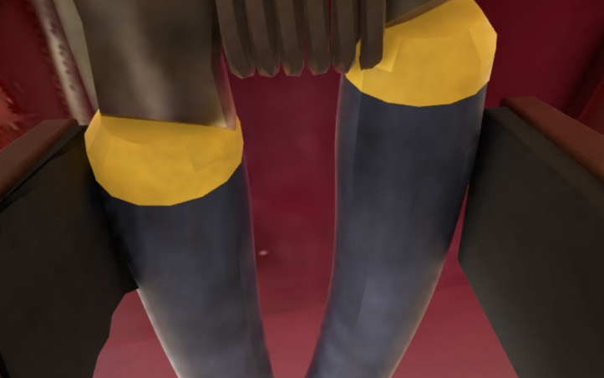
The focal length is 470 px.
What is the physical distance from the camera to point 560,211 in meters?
0.044

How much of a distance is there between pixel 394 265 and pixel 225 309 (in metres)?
0.027

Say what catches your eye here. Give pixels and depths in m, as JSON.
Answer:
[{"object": "blue handled tile nippers", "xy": [164, 206], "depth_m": 0.055}]

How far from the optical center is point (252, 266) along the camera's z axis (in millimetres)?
76

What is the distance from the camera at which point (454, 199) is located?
6.0 centimetres

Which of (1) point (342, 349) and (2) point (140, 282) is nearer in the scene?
(2) point (140, 282)

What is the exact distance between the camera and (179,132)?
5.3 centimetres

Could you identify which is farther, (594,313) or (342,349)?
(342,349)

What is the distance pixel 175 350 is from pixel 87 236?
0.033 m

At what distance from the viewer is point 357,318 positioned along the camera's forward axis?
8.1cm

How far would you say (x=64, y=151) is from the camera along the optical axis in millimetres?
55

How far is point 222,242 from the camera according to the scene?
0.063 metres

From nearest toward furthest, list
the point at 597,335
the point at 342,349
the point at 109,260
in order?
the point at 597,335, the point at 109,260, the point at 342,349

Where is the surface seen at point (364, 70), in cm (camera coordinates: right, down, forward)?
(0.7, -1.2, 4.9)

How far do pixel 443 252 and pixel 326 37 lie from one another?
40 millimetres

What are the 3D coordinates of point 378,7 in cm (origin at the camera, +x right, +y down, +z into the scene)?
(0.7, -1.6, 4.2)

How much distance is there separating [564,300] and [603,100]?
0.269 feet

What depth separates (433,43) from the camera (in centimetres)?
4.6
